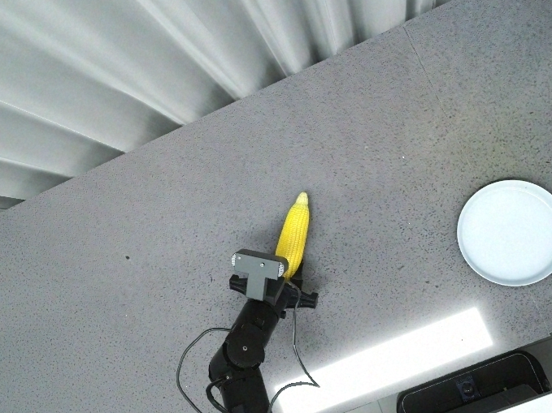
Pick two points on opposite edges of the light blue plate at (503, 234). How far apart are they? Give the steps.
True span ≈ 16.9 cm
Edges: (513, 180), (513, 286)
Span in the image = 286 - 180 = 106 px
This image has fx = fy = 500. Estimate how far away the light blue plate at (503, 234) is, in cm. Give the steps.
Depth = focal length · true span / span in the image = 500 · 16.9 / 106 = 79.7 cm
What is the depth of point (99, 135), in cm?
87.2
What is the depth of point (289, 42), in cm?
80.5
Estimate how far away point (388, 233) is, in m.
0.845
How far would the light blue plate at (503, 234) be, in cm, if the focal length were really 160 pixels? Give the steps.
Depth = focal length · true span / span in the image = 160 · 16.9 / 106 = 25.5 cm
